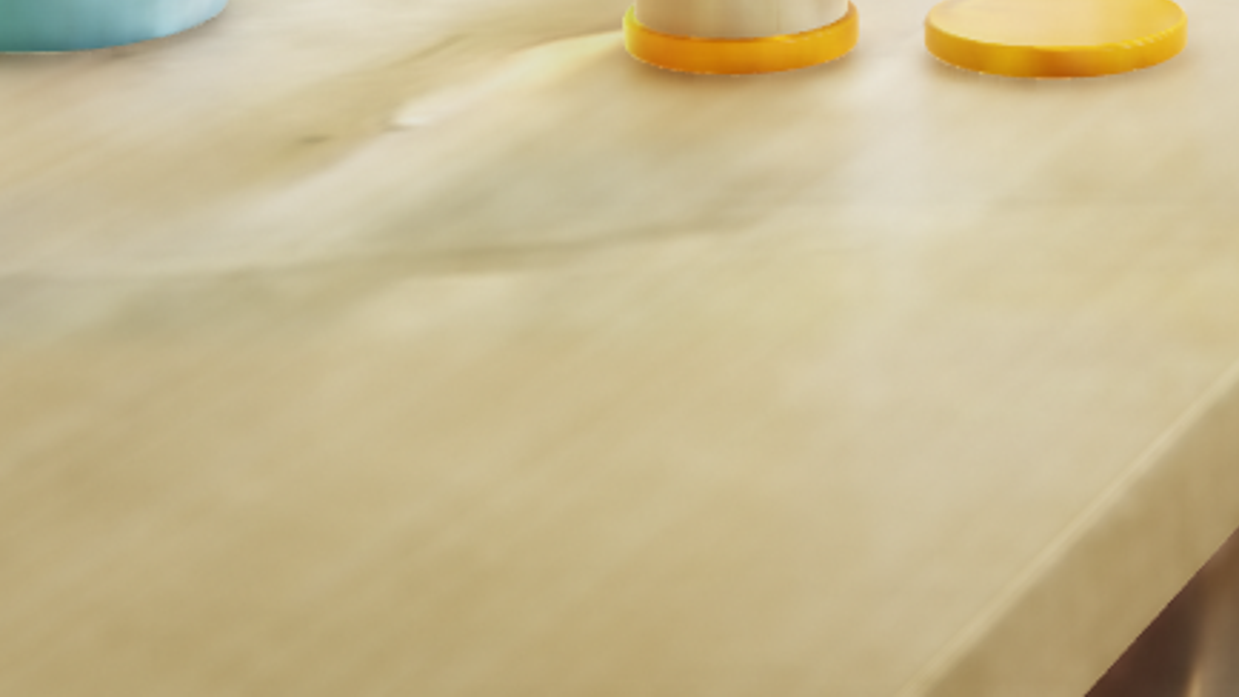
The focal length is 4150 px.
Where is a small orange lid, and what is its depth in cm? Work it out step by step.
Location: (986, 35)
Edges: (925, 31), (1187, 31)
Apparent size = 1187 − 925 = 262 px
True size ≈ 7.2 cm
Distance from the camera = focal length × true size ÷ apparent size = 4150 × 7.2 ÷ 262 = 114.0 cm
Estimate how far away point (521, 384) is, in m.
0.91
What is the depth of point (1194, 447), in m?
0.88
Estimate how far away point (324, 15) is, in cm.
121.5
